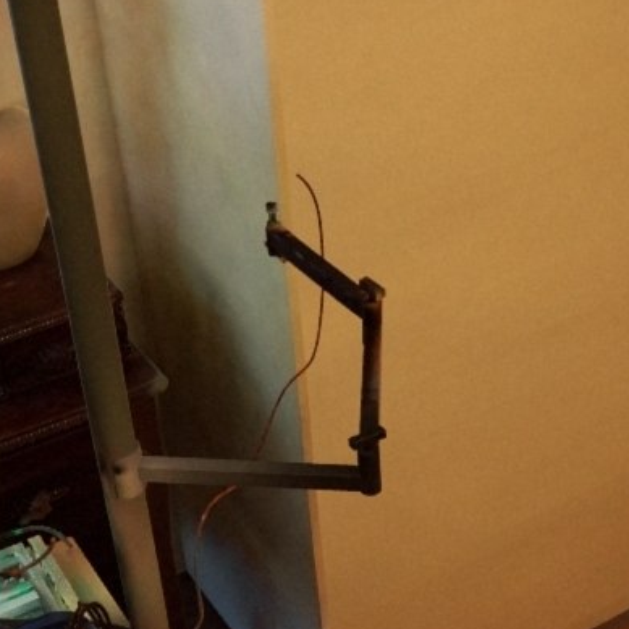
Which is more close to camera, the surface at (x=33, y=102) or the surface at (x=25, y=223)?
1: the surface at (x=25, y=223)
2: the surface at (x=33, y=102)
2
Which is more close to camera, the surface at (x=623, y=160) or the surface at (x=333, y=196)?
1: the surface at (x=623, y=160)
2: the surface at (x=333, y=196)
2
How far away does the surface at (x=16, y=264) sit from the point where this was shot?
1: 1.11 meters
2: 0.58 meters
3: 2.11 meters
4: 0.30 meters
3
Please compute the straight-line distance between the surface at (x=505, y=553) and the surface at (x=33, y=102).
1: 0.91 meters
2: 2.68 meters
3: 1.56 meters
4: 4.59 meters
3
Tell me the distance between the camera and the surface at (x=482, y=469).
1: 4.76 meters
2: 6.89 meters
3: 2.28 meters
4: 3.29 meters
3
